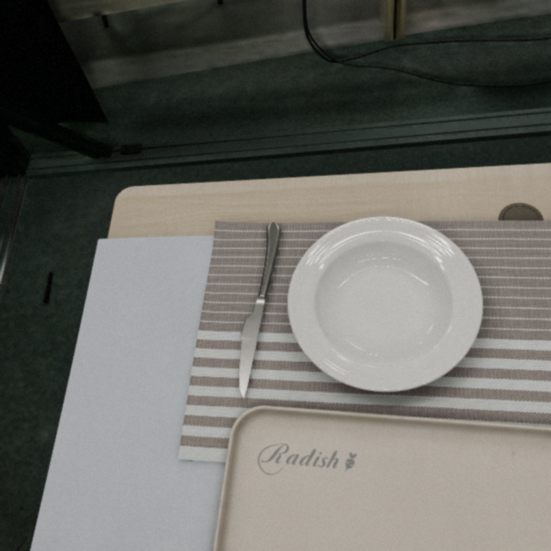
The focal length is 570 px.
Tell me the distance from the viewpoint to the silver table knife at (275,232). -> ~722 mm
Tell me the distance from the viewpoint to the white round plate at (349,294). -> ~664 mm
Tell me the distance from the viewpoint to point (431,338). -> ~618 mm
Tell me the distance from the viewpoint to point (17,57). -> ~1566 mm
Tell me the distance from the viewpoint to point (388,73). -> ~1682 mm
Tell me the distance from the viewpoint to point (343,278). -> ~674 mm
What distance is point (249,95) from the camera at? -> ~1734 mm
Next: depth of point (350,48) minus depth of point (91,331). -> ~1042 mm
